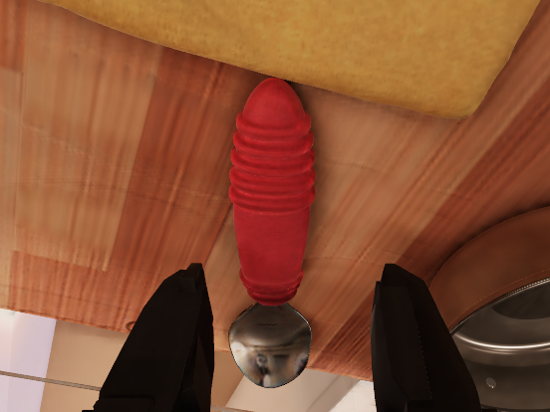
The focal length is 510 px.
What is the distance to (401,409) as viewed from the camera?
100mm

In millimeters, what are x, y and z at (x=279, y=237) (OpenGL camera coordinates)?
(1, -9, -140)

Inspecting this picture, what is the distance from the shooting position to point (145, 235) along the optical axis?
6.45 inches

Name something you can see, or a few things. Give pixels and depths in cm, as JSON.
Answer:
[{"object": "spoon", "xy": [266, 160], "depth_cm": 12.7}]

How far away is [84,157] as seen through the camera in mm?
143

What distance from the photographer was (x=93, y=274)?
0.582 ft

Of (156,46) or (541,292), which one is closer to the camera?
(156,46)

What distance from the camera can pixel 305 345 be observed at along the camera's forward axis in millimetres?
198

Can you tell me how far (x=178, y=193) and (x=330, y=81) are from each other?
61 mm

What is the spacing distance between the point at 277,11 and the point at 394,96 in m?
0.033

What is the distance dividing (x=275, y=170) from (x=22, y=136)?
2.69 inches

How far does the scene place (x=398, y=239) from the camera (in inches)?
6.41

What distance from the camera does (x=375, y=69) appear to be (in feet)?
0.364

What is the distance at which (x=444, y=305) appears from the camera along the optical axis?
0.510ft

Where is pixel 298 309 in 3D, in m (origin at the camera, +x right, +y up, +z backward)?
(0.009, -0.039, -0.190)

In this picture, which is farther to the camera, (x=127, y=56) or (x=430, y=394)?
(x=127, y=56)

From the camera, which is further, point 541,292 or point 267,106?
point 541,292

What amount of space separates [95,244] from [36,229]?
1.8 cm
